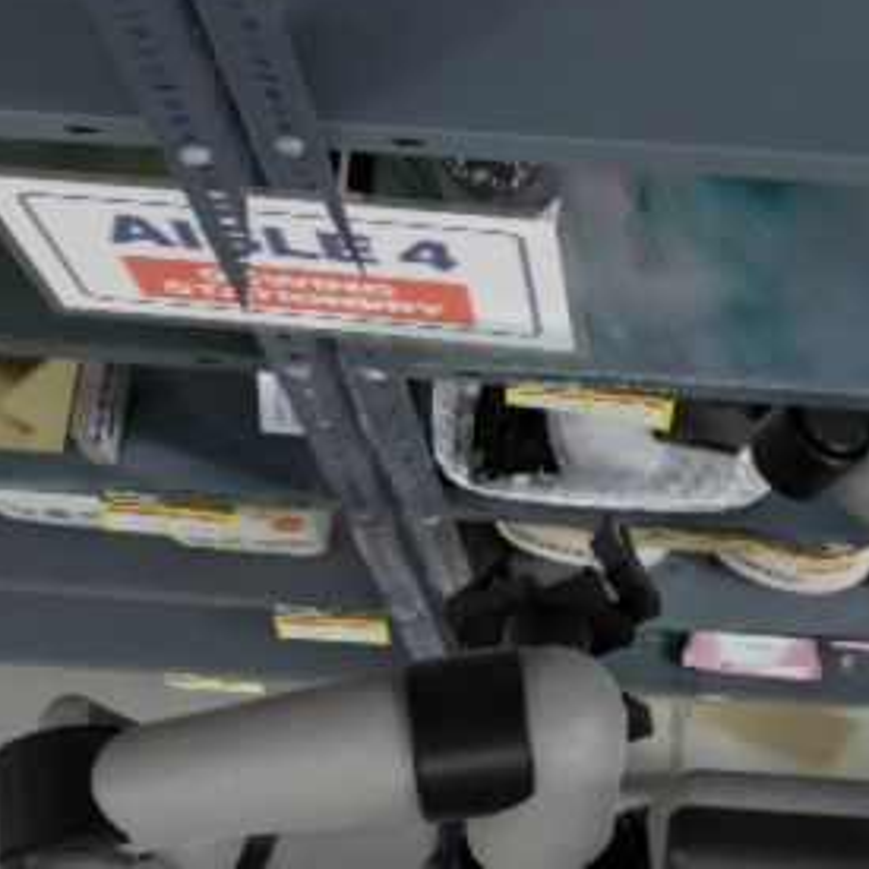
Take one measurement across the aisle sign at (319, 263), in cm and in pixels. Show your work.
True span ~ 31.5 cm
Opposite edges: (0, 235), (580, 286)
Apparent span = sqrt((580 - 0)**2 + (286 - 235)**2) = 582 px
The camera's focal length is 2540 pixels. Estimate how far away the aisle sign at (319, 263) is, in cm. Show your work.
Depth = focal length * true span / apparent span = 2540 * 31.5 / 582 = 137.5 cm
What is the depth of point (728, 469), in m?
1.911
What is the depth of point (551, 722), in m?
1.319
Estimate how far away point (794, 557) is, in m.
2.126
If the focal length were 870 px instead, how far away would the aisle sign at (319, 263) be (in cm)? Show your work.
Depth = focal length * true span / apparent span = 870 * 31.5 / 582 = 47.1 cm
